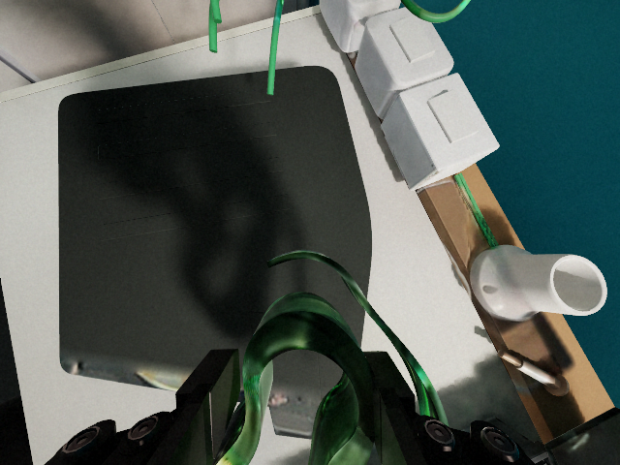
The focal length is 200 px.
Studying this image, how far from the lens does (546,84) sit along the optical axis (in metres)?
0.161

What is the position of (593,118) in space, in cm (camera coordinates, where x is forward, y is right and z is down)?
(14.6, 20.3, -8.2)

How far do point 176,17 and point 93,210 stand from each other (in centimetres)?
44.6

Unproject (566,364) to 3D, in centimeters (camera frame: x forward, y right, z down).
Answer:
(17.2, 21.7, 11.2)

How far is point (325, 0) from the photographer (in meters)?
0.210

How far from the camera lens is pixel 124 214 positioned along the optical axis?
141mm

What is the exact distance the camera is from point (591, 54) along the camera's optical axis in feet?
0.449

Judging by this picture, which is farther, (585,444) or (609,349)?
(609,349)

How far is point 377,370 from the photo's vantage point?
0.185 feet

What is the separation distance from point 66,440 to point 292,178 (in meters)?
0.271

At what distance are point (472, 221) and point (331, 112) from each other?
6.38 inches

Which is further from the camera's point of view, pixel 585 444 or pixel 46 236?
pixel 46 236

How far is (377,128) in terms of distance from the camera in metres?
0.221

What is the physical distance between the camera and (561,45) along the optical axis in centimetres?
14.7

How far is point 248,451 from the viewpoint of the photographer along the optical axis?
2.07 inches

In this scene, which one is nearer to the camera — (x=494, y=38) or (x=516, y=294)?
(x=516, y=294)

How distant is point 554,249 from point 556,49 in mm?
168
